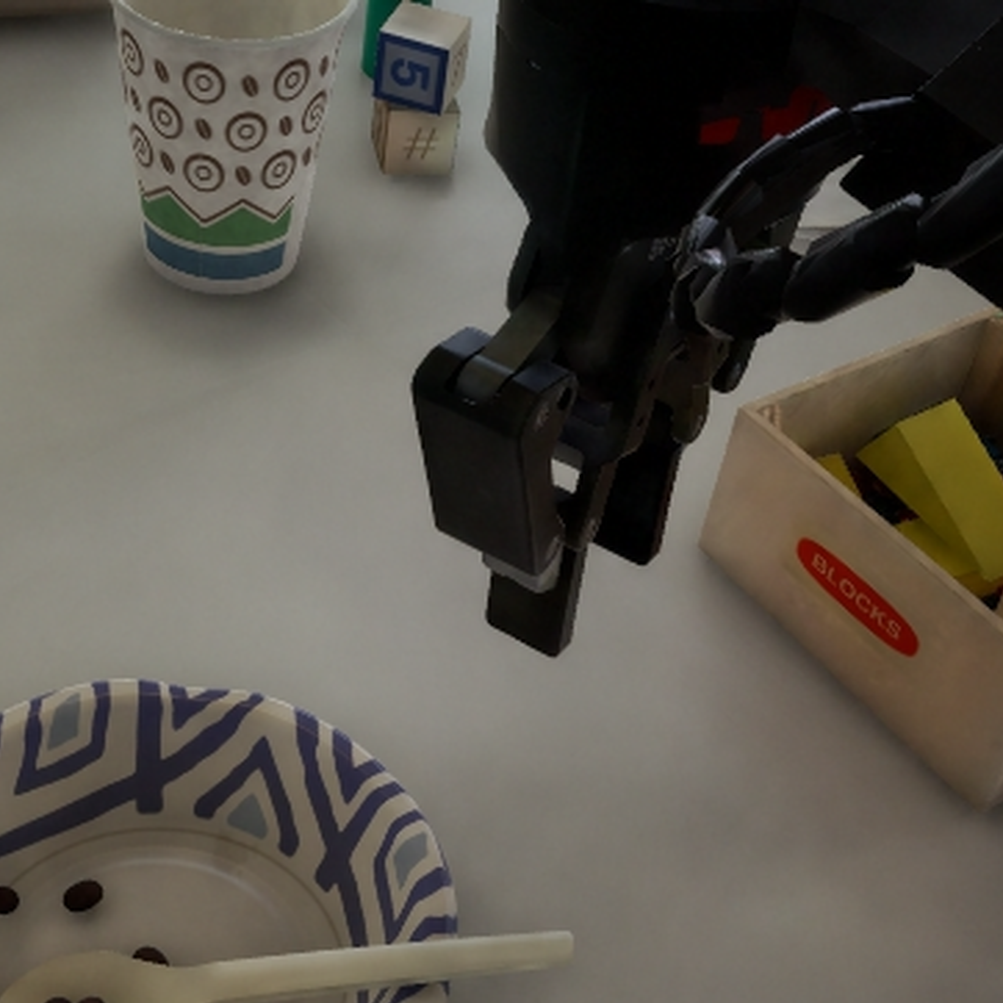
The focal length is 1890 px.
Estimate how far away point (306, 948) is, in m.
0.51
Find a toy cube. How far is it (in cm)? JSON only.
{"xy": [433, 73], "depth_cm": 75.4}
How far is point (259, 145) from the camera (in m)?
0.66
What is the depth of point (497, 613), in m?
0.47
